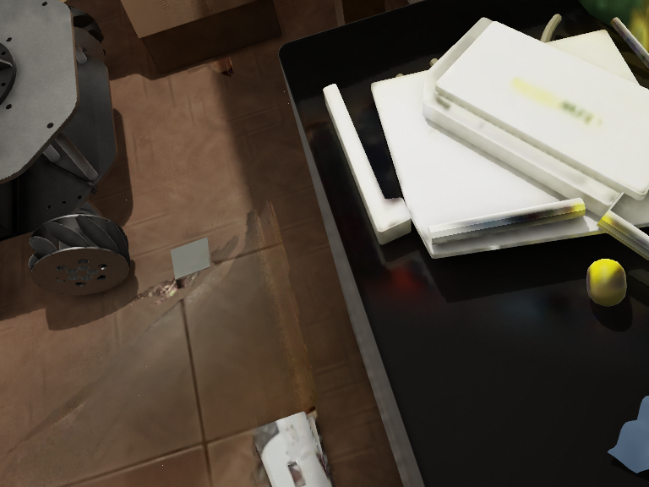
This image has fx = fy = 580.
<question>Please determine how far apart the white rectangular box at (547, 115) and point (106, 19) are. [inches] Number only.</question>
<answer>61.8</answer>
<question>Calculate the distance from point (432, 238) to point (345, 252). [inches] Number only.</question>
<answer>2.8</answer>
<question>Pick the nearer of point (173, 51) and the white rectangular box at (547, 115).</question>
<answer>white rectangular box at (547, 115)</answer>
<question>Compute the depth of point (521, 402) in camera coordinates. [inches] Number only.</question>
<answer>13.4</answer>
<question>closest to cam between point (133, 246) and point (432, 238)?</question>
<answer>point (432, 238)</answer>
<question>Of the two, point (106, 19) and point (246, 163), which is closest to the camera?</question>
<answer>point (246, 163)</answer>
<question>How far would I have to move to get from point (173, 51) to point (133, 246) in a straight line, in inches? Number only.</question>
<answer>20.6</answer>
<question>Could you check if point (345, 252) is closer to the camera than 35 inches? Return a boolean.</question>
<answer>True</answer>
